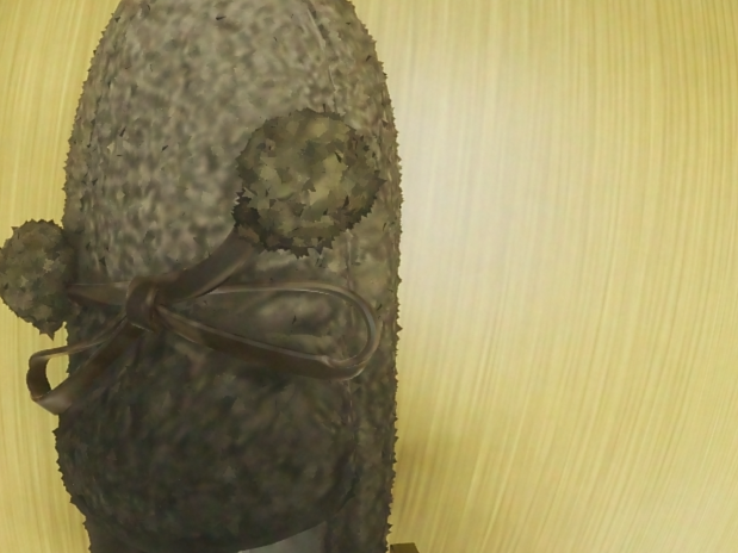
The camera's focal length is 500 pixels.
Operator: What's the z-distance of the brown fuzzy shoe at (209,211) from the camera? Report lengths in millimetres. Leave out the unit.
Robot: 88
Operator: What's the z-distance of the surface at (436,345) from the camera? Report lengths in millimetres. Leave out the unit.
Robot: 169
Operator: Let me know the depth of the surface at (29,333). Report lengths in millimetres. Leave out the unit.
Robot: 153
Operator: Need the farther of the surface at (134,423) and the surface at (456,505) from the camera.
Robot: surface at (456,505)
Operator: distance camera the surface at (329,41)
Report lengths in millimetres. Leave out the unit.
Robot: 102
